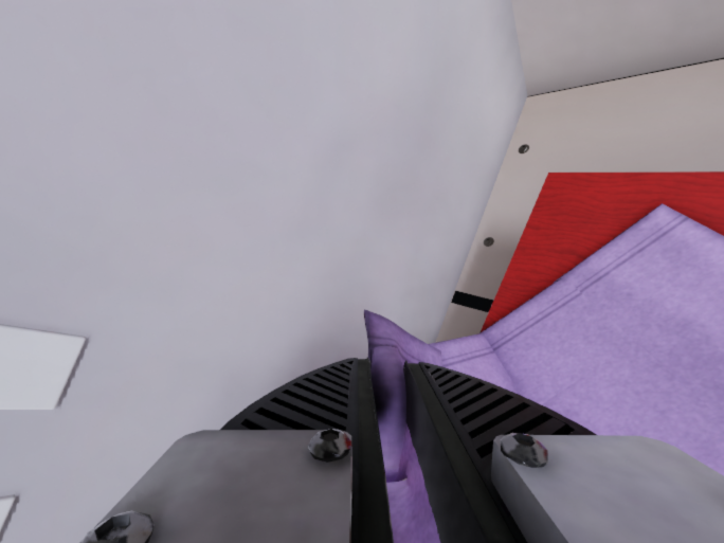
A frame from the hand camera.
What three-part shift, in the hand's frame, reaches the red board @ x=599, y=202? 18.8 centimetres right, 9.5 centimetres up and 14.1 centimetres forward, gripper frame.
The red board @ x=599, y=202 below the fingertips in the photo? No.
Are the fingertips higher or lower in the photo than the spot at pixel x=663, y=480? In the photo, the fingertips appear higher than the spot at pixel x=663, y=480.
